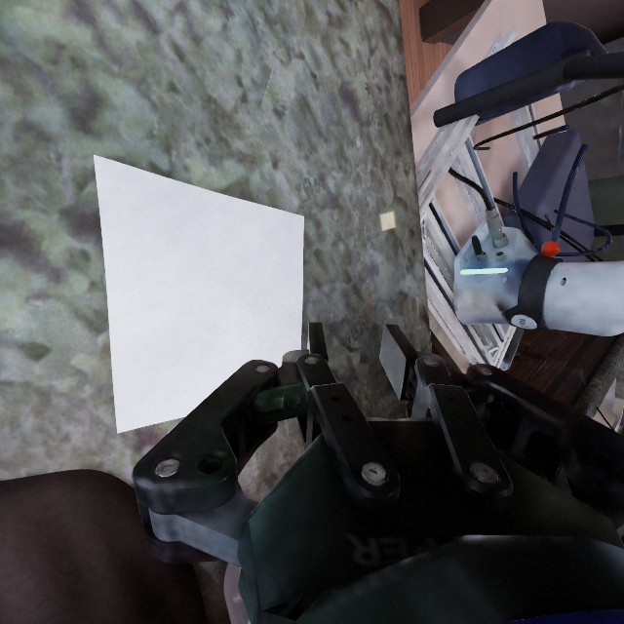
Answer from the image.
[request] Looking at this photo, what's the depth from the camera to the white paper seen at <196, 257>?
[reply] 233 mm
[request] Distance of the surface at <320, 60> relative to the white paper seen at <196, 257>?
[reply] 205 mm
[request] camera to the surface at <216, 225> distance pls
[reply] 240 mm
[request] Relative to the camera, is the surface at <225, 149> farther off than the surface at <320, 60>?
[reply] No
